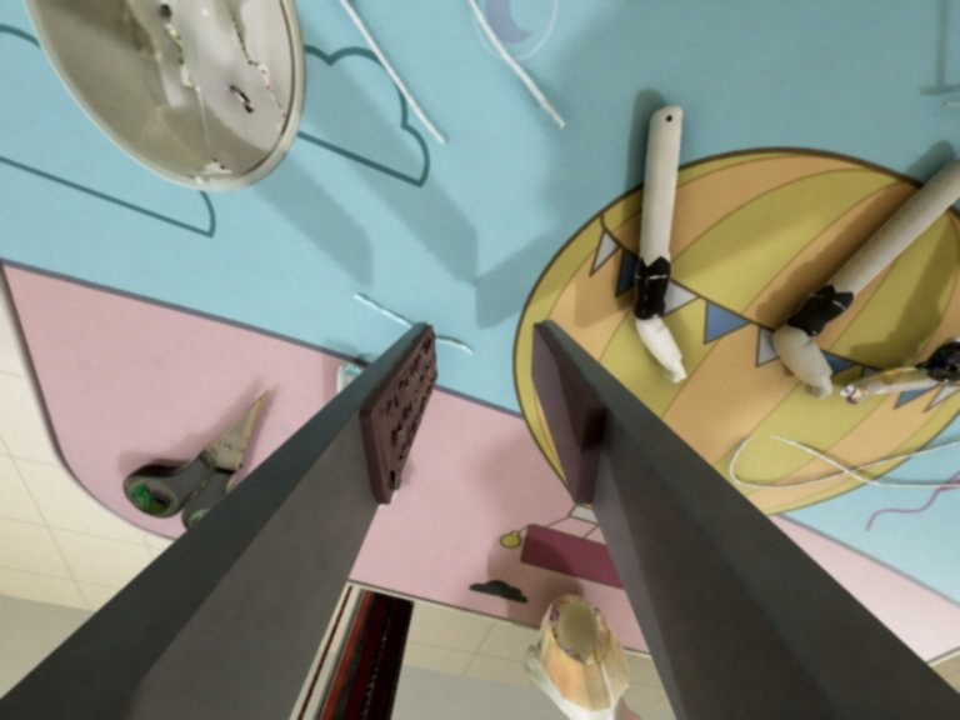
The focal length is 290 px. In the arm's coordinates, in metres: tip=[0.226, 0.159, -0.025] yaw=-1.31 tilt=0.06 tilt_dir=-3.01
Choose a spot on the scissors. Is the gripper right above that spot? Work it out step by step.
Scissors: pixel (209, 471)
Where the gripper would land: (485, 327)
Gap right in the picture ~ -0.142 m
Gap up in the picture ~ -0.072 m
Picture right, in the arm's axes = (cos(yaw), sin(yaw)) = (cos(-1.31), sin(-1.31)) = (0.258, -0.966)
Picture up, in the arm's axes = (-sin(yaw), cos(yaw)) = (0.966, 0.258)
Move = gap right * picture right + gap up * picture up = -0.142 * (0.258, -0.966) + (-0.072) * (0.966, 0.258) = (-0.106, 0.119) m
Goal = tip + move = (0.226, 0.159) + (-0.106, 0.119) = (0.120, 0.278) m
Distance to move = sqrt((-0.106)**2 + 0.119**2) = 0.159 m
Lined up (within 0.02 m)? 0.159 >= 0.02, so no
